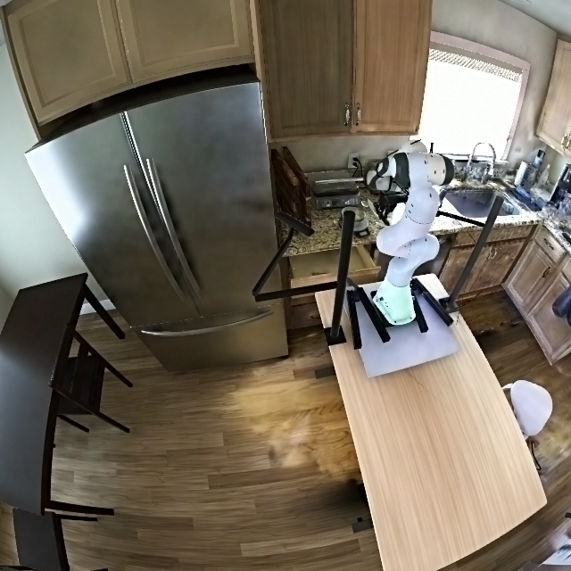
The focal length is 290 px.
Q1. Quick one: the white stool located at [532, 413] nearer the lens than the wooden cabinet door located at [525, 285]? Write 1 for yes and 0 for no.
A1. 1

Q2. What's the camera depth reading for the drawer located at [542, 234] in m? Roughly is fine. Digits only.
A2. 1.7

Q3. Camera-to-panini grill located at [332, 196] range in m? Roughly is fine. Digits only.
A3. 1.7

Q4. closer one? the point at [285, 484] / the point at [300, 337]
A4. point at [285, 484]

